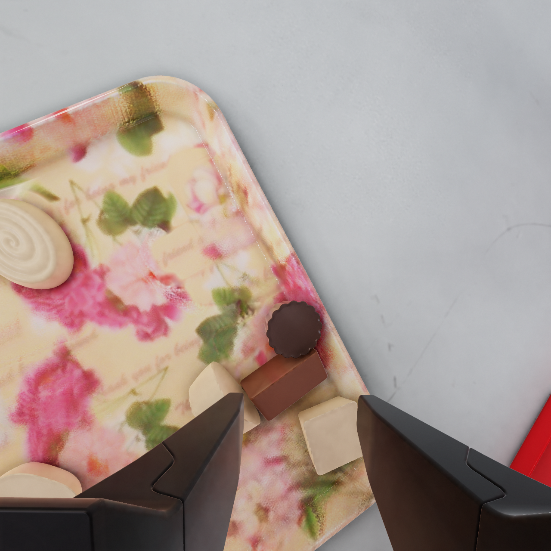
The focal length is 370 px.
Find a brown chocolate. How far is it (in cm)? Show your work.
Location: (303, 374)
Endpoints: (252, 402), (318, 353)
Span in the image = √((318 − 252)² + (402 − 353)²) = 82 px
Real span ≈ 3.4 cm
Depth = focal length × real span / span in the image = 370 × 3.4 / 82 = 15.3 cm
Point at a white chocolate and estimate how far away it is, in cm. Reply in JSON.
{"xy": [328, 454], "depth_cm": 17.0}
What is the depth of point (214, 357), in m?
0.170
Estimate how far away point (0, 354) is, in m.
0.148
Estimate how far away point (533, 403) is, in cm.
22.5
